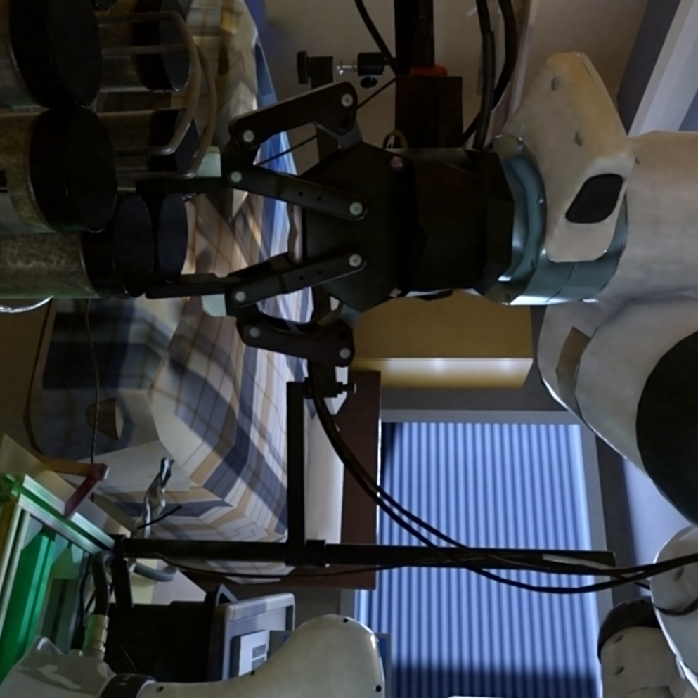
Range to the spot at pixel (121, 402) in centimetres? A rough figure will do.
161cm
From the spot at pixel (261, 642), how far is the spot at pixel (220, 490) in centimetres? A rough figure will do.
83cm
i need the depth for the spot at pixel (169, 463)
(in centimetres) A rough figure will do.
135cm
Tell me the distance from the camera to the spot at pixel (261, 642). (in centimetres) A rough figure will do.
127cm
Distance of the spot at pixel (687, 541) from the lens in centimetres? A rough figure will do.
56cm
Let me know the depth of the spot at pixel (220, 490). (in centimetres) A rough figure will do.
207cm
